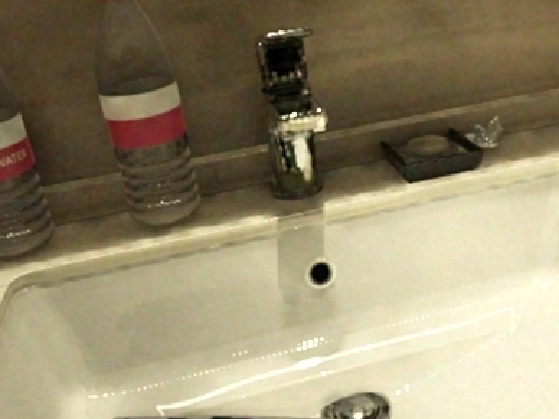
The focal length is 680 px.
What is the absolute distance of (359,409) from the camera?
1.897ft

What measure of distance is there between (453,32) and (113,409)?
470 millimetres

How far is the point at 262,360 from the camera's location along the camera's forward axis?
24.33 inches

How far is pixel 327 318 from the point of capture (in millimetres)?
631

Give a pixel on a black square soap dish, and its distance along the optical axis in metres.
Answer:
(451, 163), 0.610 metres

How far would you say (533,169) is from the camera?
61.7 cm

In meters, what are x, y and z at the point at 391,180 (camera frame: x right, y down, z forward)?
(0.106, -0.027, 0.630)

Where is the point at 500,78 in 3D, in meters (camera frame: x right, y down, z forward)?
(0.232, -0.138, 0.685)

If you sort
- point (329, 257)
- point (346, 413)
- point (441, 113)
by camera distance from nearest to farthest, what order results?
point (346, 413) → point (329, 257) → point (441, 113)

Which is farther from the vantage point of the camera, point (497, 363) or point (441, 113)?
point (441, 113)

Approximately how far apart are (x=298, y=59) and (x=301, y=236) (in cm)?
15.7

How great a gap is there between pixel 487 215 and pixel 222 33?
0.300m

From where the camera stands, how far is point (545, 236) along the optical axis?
0.639m

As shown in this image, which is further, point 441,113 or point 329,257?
point 441,113

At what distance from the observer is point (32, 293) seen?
58.5cm

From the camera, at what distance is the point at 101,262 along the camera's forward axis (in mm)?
585

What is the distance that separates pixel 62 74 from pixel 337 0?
0.258m

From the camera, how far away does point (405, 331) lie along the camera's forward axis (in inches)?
24.53
